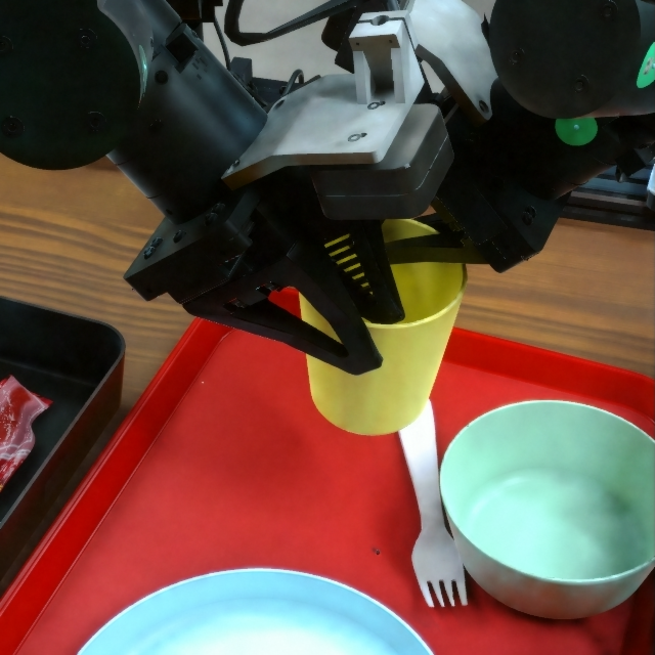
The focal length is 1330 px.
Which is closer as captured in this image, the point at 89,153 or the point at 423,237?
the point at 89,153

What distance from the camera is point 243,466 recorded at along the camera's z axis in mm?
727

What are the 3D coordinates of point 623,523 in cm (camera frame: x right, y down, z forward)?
(15.4, 10.2, 69.3)

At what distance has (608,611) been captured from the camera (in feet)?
2.150

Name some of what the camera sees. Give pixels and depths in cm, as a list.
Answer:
- green bowl [580, 471]: 71.1 cm
- white fork [444, 557]: 67.7 cm

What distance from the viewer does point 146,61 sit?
17.32 inches

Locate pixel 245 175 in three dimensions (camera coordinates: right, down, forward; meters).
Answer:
(-0.030, -0.056, 0.490)

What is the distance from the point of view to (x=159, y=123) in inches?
19.38

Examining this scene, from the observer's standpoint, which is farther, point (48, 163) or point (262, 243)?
point (262, 243)

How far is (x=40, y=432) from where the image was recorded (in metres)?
0.747

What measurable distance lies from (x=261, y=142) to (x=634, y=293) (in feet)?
1.365

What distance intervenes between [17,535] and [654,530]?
32.1 centimetres

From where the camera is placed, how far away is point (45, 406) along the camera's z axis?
2.489 ft

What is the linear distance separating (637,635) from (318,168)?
0.994ft

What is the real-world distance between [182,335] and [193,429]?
86mm

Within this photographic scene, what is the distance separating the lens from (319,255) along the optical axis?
1.679 ft

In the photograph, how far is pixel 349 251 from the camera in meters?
0.558

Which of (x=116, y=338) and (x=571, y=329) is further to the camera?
(x=571, y=329)
